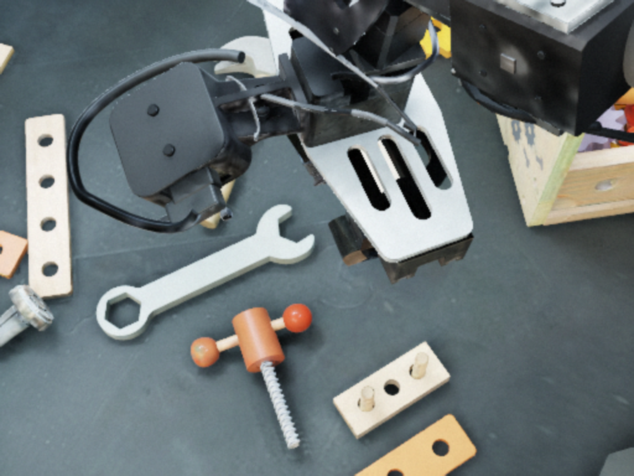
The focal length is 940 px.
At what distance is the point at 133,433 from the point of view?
2.076 ft

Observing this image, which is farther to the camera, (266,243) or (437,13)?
(266,243)

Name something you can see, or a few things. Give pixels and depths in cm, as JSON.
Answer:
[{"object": "orange strip", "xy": [406, 455], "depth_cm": 61.7}, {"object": "long wooden strip", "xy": [53, 159], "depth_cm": 71.7}, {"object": "grey wrench", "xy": [198, 280], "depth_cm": 66.8}, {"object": "grey bolt", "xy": [27, 303], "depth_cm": 63.7}]

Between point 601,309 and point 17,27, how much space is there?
0.51 meters

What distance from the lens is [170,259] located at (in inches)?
27.03

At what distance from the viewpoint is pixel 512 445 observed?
624mm

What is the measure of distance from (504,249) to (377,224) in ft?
1.00

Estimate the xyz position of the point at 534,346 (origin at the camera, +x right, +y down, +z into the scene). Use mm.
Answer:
(150, 75, 653)

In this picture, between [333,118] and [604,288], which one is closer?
[333,118]

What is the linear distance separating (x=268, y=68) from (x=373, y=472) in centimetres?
31.2

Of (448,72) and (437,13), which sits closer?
(437,13)

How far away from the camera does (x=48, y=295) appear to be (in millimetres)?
670

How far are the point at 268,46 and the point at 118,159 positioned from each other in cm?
14.4

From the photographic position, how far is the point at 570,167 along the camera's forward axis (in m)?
0.63

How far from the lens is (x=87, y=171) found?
71.9 centimetres

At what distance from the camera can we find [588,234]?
68.8 centimetres

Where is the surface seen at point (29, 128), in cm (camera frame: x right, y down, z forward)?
(-22.2, -8.5, 73.0)

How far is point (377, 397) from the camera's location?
62.8 cm
